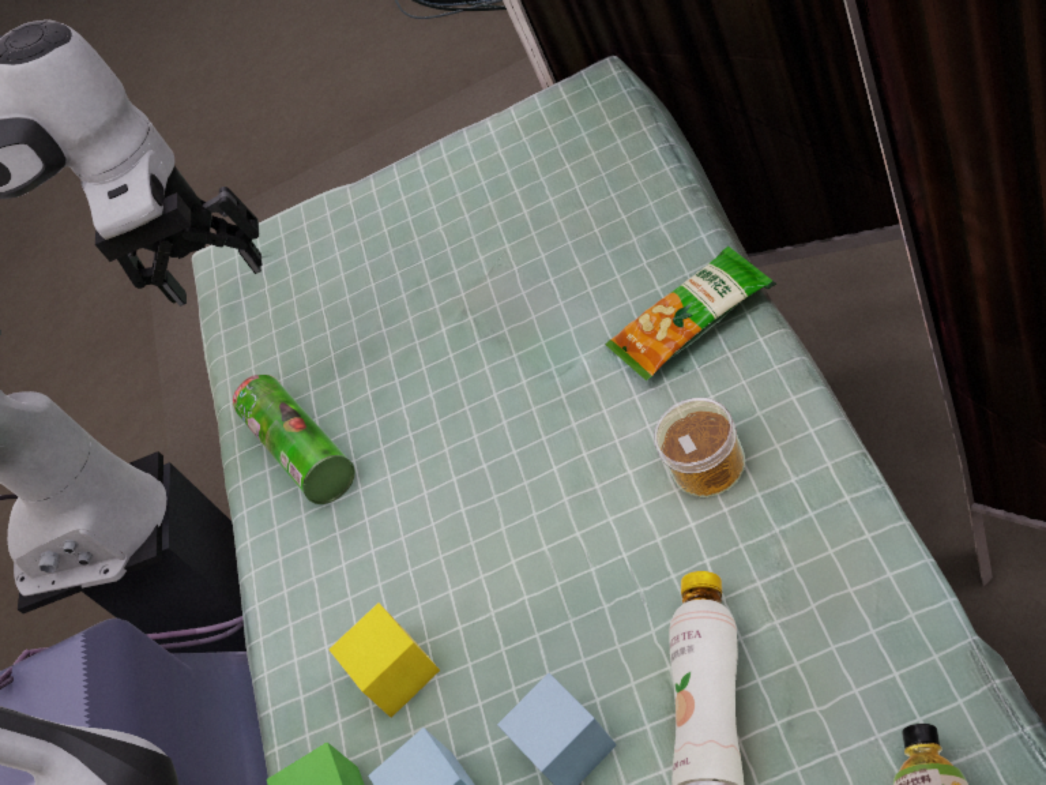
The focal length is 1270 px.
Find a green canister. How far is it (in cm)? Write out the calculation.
Pixel: (320, 458)
Edge pixels: (275, 457), (314, 422)
Span in the image = sqrt((314 - 275)^2 + (457 - 422)^2) = 52 px
Physical span ≈ 6.4 cm
Distance from the camera = focal length * physical span / span in the image = 1270 * 6.4 / 52 = 156.3 cm
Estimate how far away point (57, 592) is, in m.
1.603
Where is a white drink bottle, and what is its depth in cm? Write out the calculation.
Pixel: (691, 643)
Edge pixels: (674, 686), (735, 686)
Span in the image = 735 - 674 = 61 px
Physical span ≈ 5.6 cm
Distance from the camera = focal length * physical span / span in the image = 1270 * 5.6 / 61 = 116.6 cm
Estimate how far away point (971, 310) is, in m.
1.412
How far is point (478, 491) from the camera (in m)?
1.466
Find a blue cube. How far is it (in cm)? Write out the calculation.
Pixel: (535, 729)
Edge pixels: (521, 699), (592, 769)
Span in the image = sqrt((592 - 521)^2 + (769 - 699)^2) = 100 px
Physical span ≈ 9.6 cm
Distance from the camera = focal length * physical span / span in the image = 1270 * 9.6 / 100 = 121.9 cm
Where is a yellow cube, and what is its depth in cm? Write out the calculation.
Pixel: (373, 650)
Edge pixels: (352, 627), (415, 694)
Span in the image = sqrt((415 - 352)^2 + (694 - 627)^2) = 92 px
Physical span ≈ 9.7 cm
Distance from the camera = focal length * physical span / span in the image = 1270 * 9.7 / 92 = 133.9 cm
